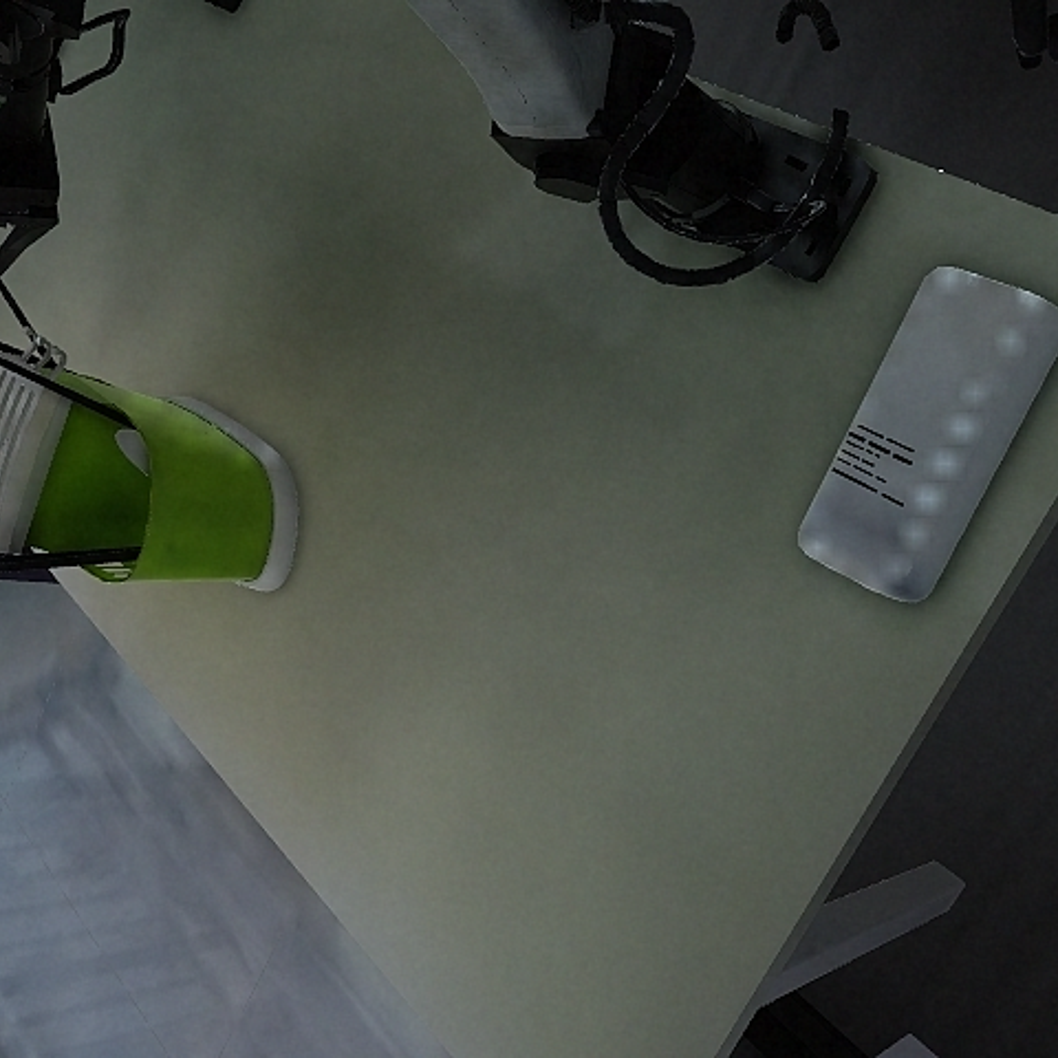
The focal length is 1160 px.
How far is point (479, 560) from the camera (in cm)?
77.3
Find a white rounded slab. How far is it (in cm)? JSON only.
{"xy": [979, 333], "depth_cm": 55.8}
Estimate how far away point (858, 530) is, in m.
0.58
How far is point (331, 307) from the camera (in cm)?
88.6
